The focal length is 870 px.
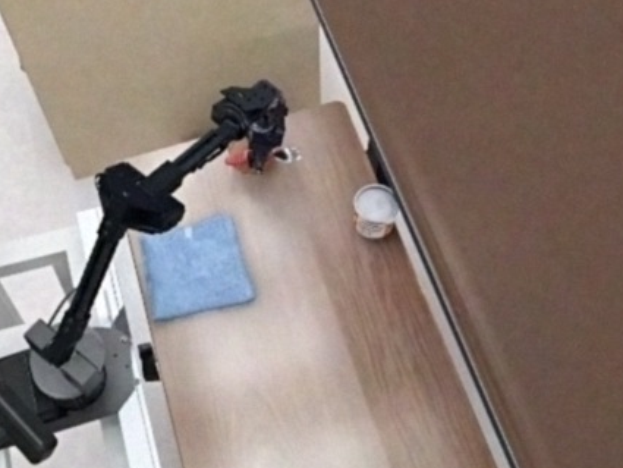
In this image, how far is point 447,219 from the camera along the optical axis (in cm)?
124.7

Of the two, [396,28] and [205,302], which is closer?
[205,302]

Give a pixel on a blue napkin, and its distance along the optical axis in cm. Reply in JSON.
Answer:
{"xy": [189, 272], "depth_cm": 129.8}

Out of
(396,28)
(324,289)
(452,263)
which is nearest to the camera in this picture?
(452,263)

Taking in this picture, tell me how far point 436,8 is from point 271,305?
555mm

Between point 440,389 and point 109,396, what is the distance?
18.19 inches

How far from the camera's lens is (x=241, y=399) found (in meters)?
1.24

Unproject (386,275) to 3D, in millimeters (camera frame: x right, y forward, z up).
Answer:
(111, 1323, -60)

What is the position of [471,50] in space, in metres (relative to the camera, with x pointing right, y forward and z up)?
(0.252, 1.380, 0.290)

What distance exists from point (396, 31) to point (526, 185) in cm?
33.0

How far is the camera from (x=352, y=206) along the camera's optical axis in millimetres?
1373

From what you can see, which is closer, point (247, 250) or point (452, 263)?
point (452, 263)

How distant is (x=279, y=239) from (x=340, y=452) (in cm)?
32.7

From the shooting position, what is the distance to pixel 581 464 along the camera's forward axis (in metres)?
1.10

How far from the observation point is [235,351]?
126.5cm

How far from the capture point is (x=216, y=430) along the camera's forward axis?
1.22m

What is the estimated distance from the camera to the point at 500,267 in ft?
3.99

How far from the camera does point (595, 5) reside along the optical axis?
1424 mm
